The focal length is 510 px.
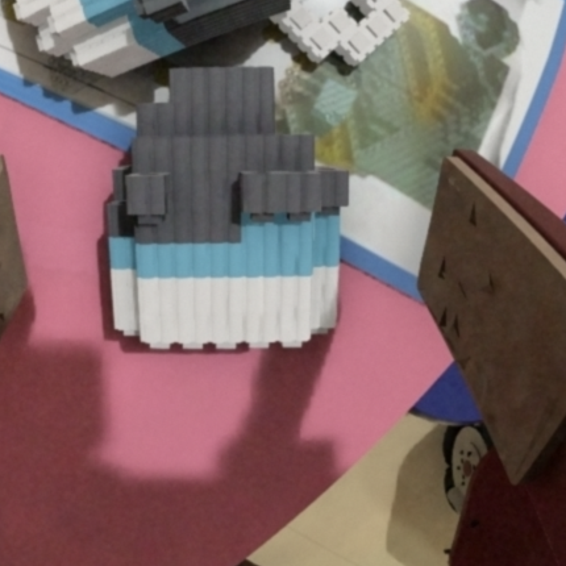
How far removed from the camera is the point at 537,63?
0.109 m

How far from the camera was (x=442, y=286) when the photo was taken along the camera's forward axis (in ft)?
0.234

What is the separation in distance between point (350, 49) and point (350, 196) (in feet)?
0.103

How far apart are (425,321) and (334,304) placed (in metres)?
0.039

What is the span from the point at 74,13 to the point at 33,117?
0.113ft

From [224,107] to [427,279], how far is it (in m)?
0.042

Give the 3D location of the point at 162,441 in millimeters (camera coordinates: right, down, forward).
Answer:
(-28, 39, 120)

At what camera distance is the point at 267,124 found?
0.266ft

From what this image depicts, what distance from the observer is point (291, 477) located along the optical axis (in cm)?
12.6

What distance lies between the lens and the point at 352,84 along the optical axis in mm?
105

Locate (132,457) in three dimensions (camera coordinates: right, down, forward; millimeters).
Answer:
(-36, 44, 120)

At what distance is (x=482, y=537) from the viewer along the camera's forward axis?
0.594m

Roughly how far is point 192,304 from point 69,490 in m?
0.076

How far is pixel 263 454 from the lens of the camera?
124 millimetres

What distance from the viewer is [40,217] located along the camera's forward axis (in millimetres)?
104

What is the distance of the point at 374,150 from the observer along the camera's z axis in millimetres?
108

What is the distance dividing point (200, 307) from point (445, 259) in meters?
0.039

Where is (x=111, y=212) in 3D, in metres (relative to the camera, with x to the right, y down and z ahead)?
(-0.029, -0.012, 0.082)
